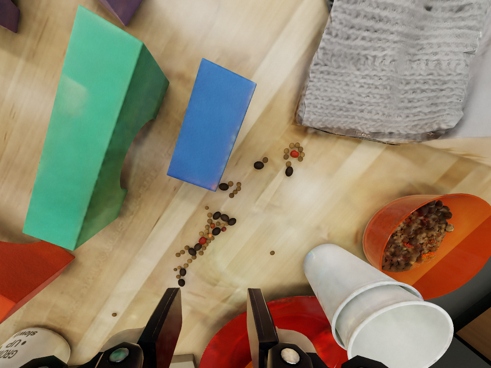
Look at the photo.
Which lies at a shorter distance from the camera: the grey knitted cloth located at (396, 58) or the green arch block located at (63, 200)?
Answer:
The green arch block.
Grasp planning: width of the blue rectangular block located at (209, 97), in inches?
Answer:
Around 1.4in.
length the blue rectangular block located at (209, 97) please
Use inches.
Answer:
Around 2.9in.
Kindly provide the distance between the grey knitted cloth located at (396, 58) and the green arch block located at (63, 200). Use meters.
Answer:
Around 0.285m.
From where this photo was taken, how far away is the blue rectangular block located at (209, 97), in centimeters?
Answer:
Around 12.5cm.
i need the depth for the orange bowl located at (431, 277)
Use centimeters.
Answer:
Around 23.3cm.
